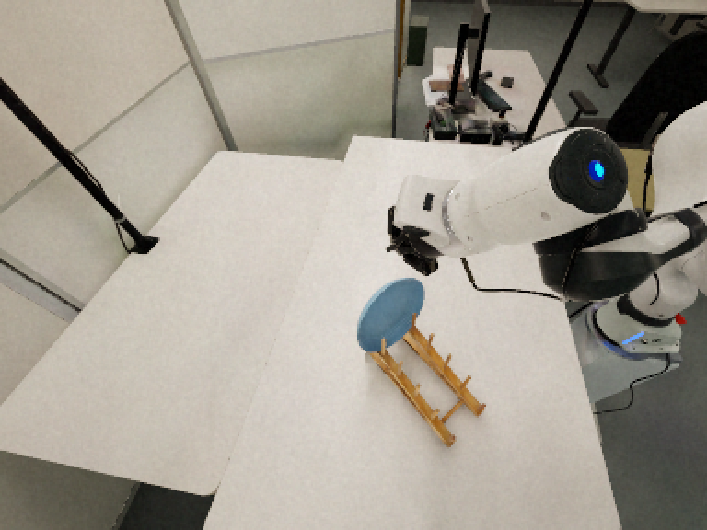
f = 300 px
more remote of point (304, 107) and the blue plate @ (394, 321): point (304, 107)
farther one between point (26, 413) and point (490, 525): point (26, 413)
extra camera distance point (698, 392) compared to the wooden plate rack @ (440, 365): 0.62 m
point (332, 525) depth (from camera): 0.59 m
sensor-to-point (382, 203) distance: 1.15 m
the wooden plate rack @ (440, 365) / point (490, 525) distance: 0.31 m
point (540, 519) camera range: 0.56 m
